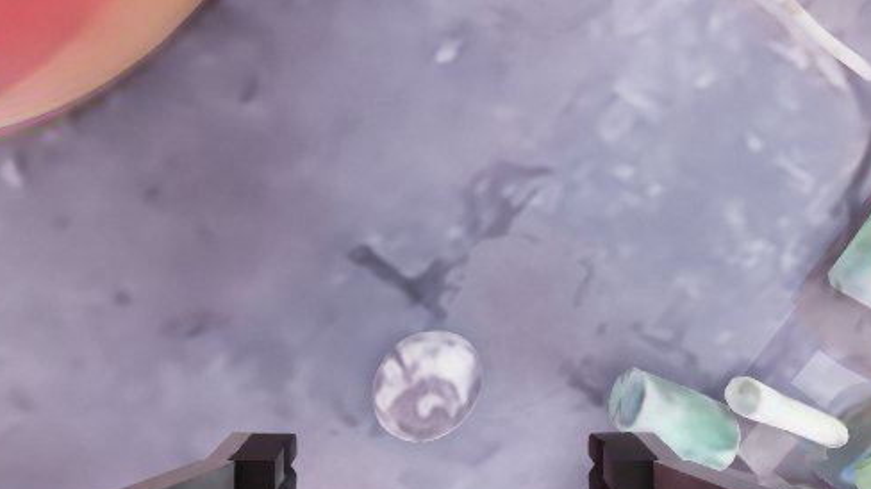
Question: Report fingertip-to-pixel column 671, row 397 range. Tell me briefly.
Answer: Pixel column 671, row 397 is 6.5 cm away.

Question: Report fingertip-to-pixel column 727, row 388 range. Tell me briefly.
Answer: Pixel column 727, row 388 is 9.0 cm away.

